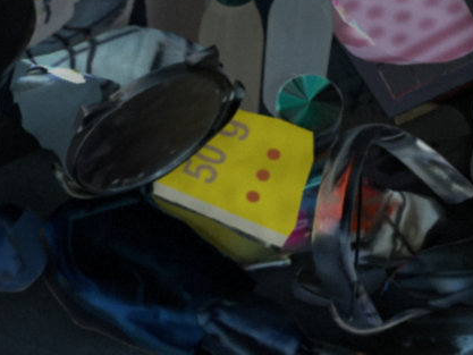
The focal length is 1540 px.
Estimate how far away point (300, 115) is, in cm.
142.0
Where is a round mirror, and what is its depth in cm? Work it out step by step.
Position in the image: (148, 151)
Opposite edges: (57, 180), (243, 87)
Span in the image = √((243 − 57)² + (180 − 87)²) = 208 px
True span ≈ 17.9 cm
Distance = focal length × true span ÷ span in the image = 1540 × 17.9 ÷ 208 = 132.5 cm
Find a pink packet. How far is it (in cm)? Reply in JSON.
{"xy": [436, 22], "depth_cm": 148.5}
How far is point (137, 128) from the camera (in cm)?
129.5
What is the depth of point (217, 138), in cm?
142.4
